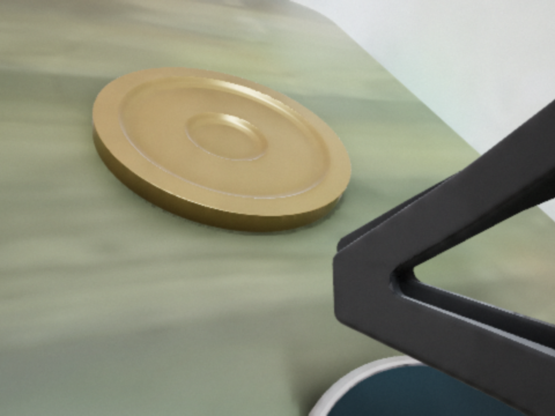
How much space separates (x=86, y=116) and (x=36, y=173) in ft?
0.147

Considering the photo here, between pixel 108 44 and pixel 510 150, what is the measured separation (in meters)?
0.235

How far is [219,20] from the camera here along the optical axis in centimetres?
34.4

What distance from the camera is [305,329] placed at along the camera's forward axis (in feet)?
0.513

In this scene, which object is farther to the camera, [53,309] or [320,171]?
[320,171]

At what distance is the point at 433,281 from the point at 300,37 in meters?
0.231

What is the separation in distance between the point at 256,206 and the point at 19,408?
0.097 metres

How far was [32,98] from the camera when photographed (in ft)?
0.680

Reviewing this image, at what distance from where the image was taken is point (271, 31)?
35.7 cm

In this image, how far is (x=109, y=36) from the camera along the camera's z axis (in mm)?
274

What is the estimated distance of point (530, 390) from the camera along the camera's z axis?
76 mm

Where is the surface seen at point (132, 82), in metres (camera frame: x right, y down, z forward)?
(-0.064, -0.055, 0.224)

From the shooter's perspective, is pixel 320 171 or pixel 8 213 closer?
pixel 8 213

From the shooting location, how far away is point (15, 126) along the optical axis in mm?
190

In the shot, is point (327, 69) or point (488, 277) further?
point (327, 69)

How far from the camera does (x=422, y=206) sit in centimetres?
9.6

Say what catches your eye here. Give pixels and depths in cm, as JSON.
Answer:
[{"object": "round gold lid", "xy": [191, 131], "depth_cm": 21.7}]

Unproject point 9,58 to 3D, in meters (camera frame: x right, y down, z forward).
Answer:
(-0.121, -0.068, 0.226)
